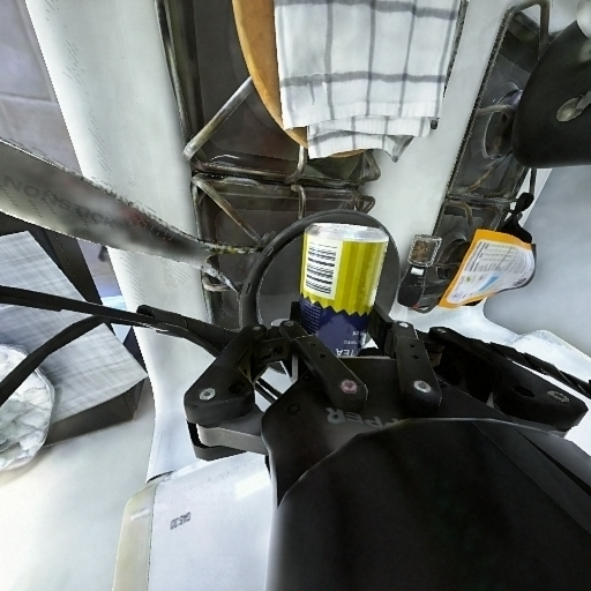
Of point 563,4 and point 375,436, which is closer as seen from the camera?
point 375,436

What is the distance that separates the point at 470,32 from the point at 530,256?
35.7 centimetres

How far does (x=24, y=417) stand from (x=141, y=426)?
0.608 feet

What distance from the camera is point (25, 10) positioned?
1.983 feet

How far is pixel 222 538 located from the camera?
160 millimetres

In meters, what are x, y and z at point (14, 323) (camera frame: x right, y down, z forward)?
(-0.434, 0.044, 0.315)

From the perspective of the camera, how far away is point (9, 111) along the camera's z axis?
66.3 centimetres

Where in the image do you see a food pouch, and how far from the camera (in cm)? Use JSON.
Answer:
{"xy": [501, 262], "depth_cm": 36.4}

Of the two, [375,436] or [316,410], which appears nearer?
[375,436]

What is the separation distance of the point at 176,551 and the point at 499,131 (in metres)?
0.638

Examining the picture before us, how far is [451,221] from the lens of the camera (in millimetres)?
413

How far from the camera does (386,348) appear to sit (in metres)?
0.132

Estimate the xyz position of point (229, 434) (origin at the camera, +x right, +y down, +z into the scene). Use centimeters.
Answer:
(-2.2, 4.7, 6.9)

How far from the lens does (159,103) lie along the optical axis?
0.172m

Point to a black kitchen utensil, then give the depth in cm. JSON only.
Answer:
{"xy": [524, 236], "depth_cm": 40.5}

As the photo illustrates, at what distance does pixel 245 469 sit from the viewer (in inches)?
7.58

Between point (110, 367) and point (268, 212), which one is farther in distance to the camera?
point (110, 367)

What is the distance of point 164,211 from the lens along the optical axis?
0.204 m

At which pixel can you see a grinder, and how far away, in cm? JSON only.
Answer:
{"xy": [424, 244], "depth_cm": 32.4}

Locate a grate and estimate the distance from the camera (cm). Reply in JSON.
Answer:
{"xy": [457, 203], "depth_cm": 33.5}

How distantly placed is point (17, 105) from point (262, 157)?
106.9 centimetres
